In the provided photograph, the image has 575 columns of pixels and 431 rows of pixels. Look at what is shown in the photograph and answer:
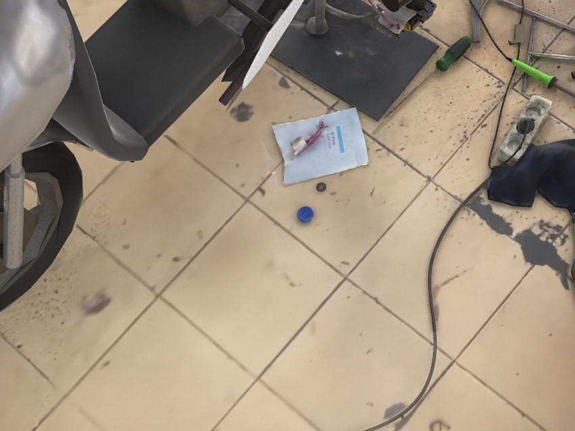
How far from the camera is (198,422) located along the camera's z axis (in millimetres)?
2310

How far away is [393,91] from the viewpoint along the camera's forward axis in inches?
100.26

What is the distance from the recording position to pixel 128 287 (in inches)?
96.19

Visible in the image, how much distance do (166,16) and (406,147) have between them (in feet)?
2.025

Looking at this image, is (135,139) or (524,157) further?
(524,157)

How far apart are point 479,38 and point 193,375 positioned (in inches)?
40.36

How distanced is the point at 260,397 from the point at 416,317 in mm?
376

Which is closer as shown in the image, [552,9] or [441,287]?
[441,287]

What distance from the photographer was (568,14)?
2.581m

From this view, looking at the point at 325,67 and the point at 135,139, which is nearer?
the point at 135,139

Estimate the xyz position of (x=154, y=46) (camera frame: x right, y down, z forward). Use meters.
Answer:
(-0.283, -0.358, 2.310)

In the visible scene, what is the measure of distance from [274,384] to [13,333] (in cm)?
60.3

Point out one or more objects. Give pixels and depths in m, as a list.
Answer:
- parts bag (309, 151): 2.512 m
- dark rag (555, 176): 2.399 m

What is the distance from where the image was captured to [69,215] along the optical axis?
238.2cm

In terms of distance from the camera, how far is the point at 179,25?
7.621 feet

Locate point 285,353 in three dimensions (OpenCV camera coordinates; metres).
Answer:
(-0.004, 0.298, 2.346)

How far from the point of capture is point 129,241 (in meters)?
2.486

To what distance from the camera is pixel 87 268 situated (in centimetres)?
247.2
